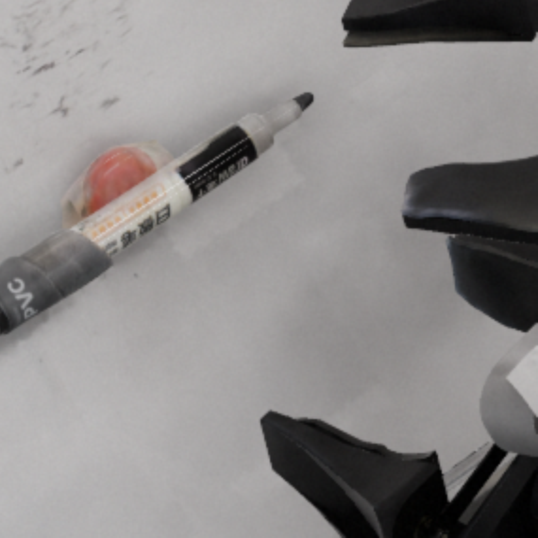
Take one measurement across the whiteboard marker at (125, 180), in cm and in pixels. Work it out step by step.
Actual size ≈ 3.1 cm
Endpoints: (104, 151), (159, 226)
Apparent size = √((159 - 104)² + (226 - 151)²) = 93 px
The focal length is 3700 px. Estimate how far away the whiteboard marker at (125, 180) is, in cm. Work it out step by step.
Depth = focal length × actual size / apparent size = 3700 × 3.1 / 93 = 123.3 cm
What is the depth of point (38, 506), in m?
1.255
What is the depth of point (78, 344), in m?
1.244
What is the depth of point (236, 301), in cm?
127.4
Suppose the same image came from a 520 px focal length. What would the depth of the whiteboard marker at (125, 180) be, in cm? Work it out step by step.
Depth = focal length × actual size / apparent size = 520 × 3.1 / 93 = 17.3 cm
